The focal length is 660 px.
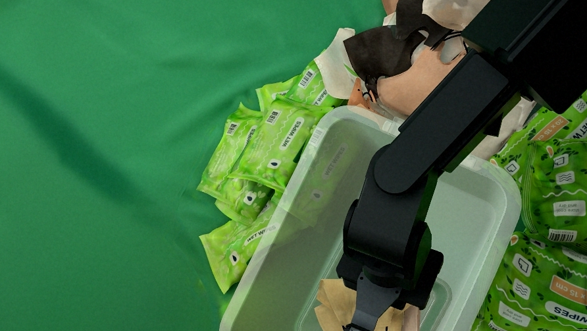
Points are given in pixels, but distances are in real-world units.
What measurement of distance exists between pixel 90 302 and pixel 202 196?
240 mm

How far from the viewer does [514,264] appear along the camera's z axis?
715 mm

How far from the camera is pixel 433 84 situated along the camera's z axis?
0.849 metres

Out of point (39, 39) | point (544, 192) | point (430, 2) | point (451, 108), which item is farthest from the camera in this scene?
point (39, 39)

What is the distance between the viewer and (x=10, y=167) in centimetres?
110.8

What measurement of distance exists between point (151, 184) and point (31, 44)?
35.8 centimetres

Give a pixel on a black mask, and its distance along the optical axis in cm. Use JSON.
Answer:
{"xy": [394, 56], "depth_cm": 90.0}

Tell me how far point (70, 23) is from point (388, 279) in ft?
2.476

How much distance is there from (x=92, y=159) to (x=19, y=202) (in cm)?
15.0

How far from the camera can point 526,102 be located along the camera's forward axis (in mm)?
815

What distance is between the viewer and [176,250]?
3.212 ft

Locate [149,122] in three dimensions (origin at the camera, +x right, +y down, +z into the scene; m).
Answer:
(-0.226, -0.067, 1.035)

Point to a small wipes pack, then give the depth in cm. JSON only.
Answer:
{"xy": [262, 165], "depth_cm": 87.2}

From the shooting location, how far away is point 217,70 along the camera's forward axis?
1.013m

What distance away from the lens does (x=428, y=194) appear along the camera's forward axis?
631 millimetres

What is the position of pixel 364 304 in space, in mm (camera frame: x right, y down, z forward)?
(74, 145, 685)

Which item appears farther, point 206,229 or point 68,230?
point 68,230

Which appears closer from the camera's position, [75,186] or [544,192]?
[544,192]

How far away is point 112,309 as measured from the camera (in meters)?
0.996
